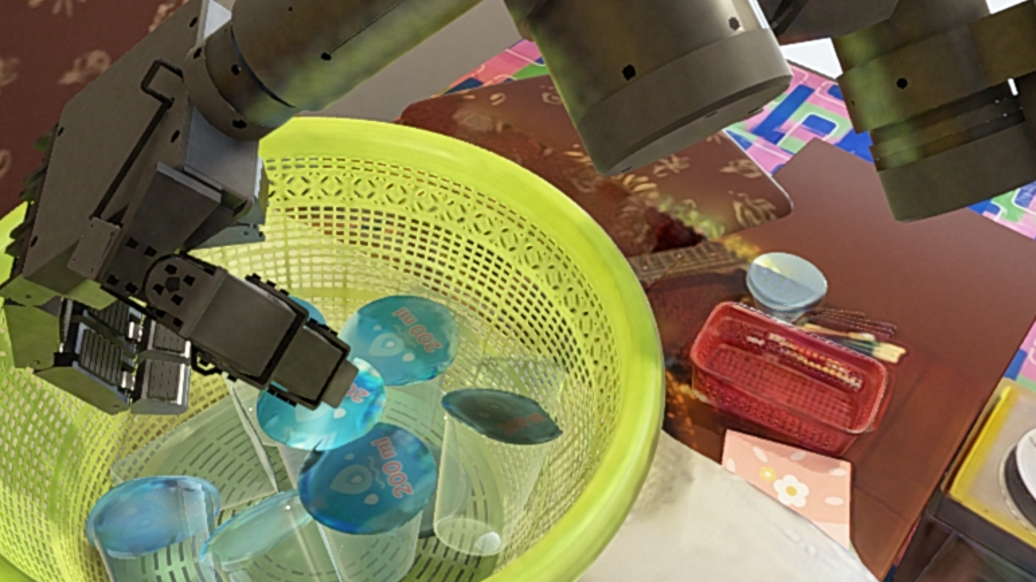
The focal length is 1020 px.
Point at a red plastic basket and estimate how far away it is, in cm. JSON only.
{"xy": [836, 421], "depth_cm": 127.5}
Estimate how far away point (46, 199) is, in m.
0.424
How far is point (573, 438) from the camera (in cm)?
55.3
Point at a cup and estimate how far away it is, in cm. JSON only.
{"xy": [477, 507], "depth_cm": 55.9}
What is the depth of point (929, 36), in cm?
47.4
